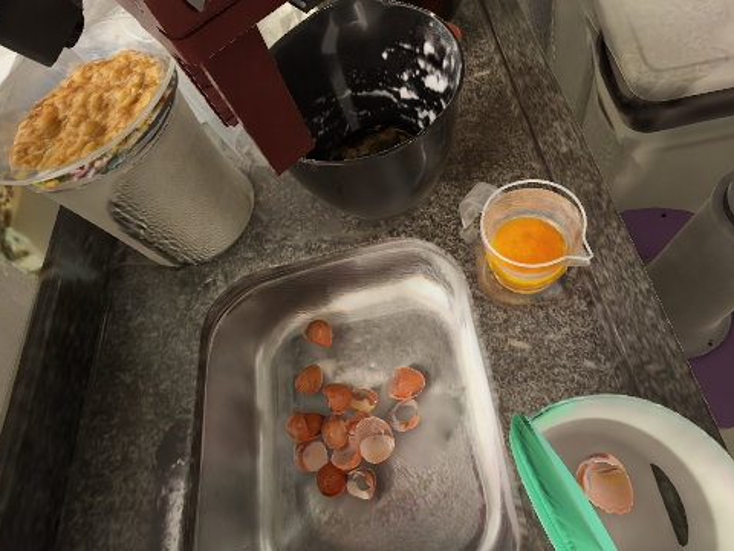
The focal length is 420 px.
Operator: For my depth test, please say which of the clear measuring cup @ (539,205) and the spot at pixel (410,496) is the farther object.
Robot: the spot at pixel (410,496)
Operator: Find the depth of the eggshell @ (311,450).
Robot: roughly 58.4 centimetres
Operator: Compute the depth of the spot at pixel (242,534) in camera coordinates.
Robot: roughly 50.4 centimetres
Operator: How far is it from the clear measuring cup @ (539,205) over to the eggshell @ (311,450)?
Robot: roughly 43.7 centimetres
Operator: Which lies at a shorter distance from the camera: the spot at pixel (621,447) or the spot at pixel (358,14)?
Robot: the spot at pixel (621,447)
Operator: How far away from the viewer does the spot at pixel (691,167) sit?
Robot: roughly 98.0 centimetres
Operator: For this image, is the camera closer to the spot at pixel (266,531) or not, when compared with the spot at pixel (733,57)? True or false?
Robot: true
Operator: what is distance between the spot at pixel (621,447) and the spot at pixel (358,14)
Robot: roughly 52.4 centimetres
